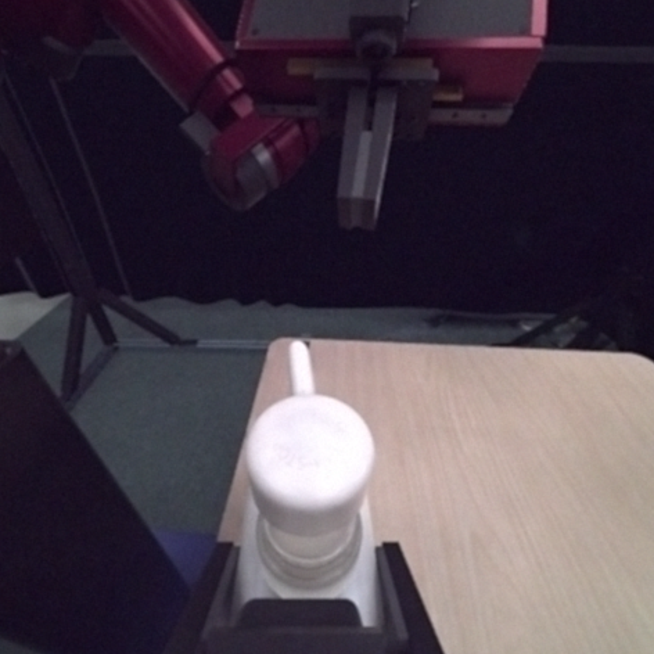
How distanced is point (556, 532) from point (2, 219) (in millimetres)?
560

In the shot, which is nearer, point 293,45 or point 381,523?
point 293,45

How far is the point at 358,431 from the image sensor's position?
82mm

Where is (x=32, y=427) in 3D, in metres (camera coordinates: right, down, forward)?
(-0.271, 0.092, 0.291)

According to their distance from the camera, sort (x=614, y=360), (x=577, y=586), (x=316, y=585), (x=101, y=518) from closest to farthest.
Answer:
(x=316, y=585), (x=577, y=586), (x=101, y=518), (x=614, y=360)

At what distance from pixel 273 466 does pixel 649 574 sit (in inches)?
16.42

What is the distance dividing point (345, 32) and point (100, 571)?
577mm

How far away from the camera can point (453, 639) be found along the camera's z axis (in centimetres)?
25.7

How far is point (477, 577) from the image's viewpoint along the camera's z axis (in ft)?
0.954

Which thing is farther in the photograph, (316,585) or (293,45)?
(293,45)

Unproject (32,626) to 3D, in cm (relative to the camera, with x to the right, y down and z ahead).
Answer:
(-28.1, 28.6, 29.9)

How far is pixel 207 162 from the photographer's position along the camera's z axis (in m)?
0.396

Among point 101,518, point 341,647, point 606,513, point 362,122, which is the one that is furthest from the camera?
point 101,518

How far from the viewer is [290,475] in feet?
0.234

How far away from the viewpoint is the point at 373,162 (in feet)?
0.515

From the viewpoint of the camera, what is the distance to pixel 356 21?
0.137 meters

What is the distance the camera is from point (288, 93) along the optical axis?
192mm

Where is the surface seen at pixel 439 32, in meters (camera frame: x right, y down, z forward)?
(0.053, -0.140, 0.159)

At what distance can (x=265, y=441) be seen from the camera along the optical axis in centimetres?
7.8

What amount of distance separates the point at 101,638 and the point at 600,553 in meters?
0.571

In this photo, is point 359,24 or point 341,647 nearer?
point 341,647

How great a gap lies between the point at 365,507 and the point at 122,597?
516 millimetres

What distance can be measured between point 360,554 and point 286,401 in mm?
72
